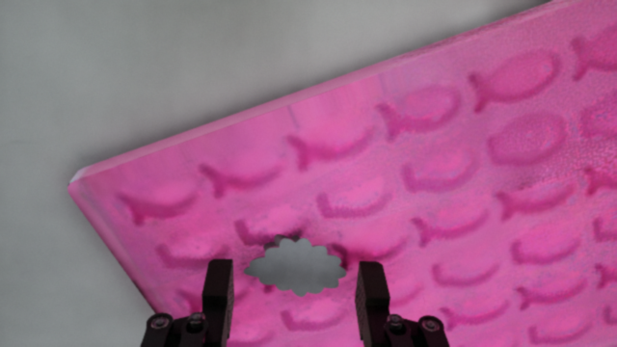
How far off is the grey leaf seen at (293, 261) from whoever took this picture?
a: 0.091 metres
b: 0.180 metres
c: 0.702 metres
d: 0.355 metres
b: 0.180 metres
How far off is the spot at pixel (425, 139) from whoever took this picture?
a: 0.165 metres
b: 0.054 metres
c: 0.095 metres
a: 0.165 metres
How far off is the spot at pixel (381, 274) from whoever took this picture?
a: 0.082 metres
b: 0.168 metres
b: 0.168 metres
